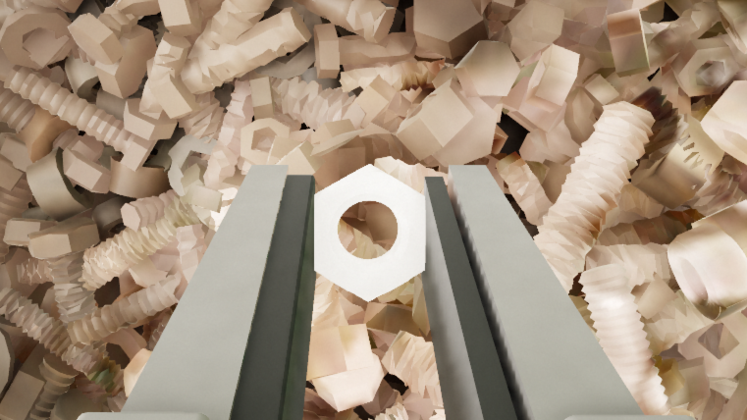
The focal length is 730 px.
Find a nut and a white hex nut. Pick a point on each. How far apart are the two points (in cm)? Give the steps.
Nut: pixel (723, 279), depth ≈ 10.3 cm
White hex nut: pixel (377, 188), depth ≈ 7.8 cm
Offset across the image ≈ 5.2 cm
Depth offset = 10.3 − 7.8 = 2.5 cm
Distance = √(offset across the image² + depth offset²) = √(5.2² + 2.5²) = 5.8 cm
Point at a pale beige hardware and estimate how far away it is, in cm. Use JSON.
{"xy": [260, 61], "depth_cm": 13.9}
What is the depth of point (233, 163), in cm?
14.6
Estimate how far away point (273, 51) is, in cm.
13.8
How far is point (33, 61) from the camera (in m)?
0.141
